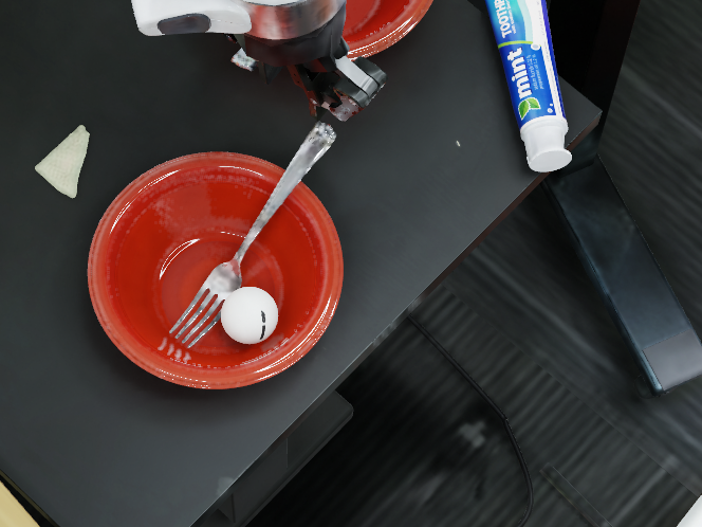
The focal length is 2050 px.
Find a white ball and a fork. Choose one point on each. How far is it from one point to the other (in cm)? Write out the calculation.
White ball: at (253, 310), depth ≈ 141.0 cm
Fork: at (226, 284), depth ≈ 144.7 cm
Gap across the image ≈ 2.7 cm
Depth gap = 144.7 - 141.0 = 3.7 cm
Distance = √(gap across the image² + depth gap²) = √(2.7² + 3.7²) = 4.6 cm
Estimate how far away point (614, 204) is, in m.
2.208
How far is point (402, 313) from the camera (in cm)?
145.7
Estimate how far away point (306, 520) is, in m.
2.158
